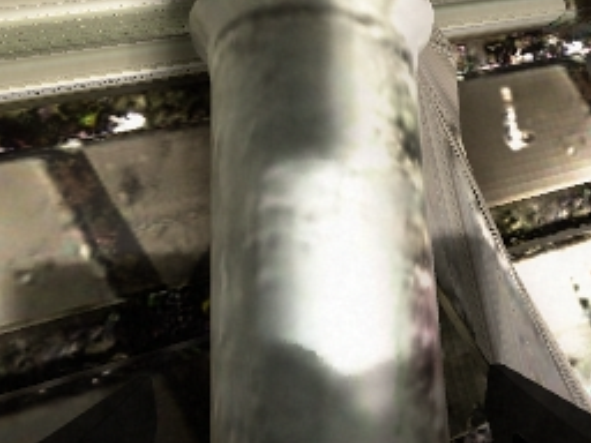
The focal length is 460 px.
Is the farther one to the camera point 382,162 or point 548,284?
point 548,284

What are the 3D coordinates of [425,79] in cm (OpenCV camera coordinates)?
(4.1, -4.5, 13.8)

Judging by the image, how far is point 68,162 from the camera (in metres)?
0.13

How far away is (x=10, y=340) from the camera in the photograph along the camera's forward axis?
13.6 centimetres

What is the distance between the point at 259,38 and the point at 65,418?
0.338ft

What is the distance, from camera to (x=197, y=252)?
13.0 cm

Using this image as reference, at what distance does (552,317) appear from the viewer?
14.5 cm

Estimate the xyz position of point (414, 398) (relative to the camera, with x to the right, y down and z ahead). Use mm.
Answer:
(22, 31, 85)

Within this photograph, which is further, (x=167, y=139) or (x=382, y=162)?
(x=167, y=139)

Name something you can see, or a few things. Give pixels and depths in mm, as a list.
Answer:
- silver metal cylinder (338, 409): 80 mm

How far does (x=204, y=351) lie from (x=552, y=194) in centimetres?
13.3

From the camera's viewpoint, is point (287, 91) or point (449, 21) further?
point (449, 21)

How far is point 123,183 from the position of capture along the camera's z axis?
0.13m

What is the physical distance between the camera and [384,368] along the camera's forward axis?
3.25 inches

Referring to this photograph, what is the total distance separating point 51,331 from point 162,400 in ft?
0.13

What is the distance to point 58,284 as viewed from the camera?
0.409 feet

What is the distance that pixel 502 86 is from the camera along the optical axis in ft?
0.49

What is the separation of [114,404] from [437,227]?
9.2 cm
